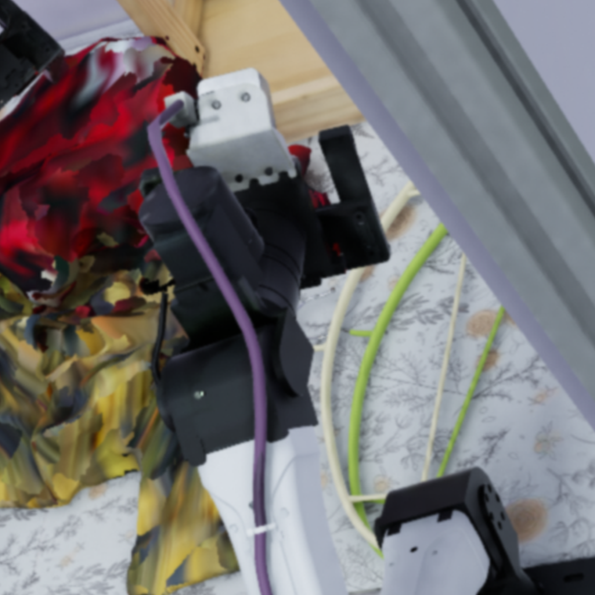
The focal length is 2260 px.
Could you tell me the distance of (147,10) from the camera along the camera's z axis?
212.1 cm

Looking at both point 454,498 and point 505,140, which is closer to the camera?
point 505,140

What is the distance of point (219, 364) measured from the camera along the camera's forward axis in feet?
4.358

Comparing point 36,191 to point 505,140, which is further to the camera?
point 36,191

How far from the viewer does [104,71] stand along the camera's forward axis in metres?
2.138

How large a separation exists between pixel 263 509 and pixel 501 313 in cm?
57.8

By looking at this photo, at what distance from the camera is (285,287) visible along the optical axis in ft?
4.589

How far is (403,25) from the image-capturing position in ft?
2.552

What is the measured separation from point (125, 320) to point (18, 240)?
118 millimetres

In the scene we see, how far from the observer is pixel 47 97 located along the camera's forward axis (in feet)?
7.133

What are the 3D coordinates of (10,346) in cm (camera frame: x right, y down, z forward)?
(-25.3, 4.3, 199.0)

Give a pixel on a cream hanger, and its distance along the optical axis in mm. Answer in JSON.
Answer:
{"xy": [343, 497], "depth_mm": 1790}

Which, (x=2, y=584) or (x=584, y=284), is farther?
(x=2, y=584)

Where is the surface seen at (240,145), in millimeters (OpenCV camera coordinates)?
(-36, -95, 1423)

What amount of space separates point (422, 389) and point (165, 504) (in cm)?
23.9

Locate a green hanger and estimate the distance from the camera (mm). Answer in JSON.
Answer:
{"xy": [353, 464], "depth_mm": 1822}

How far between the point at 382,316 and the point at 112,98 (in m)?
0.367

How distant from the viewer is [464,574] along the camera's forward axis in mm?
1531

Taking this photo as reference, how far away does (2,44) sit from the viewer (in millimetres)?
2003
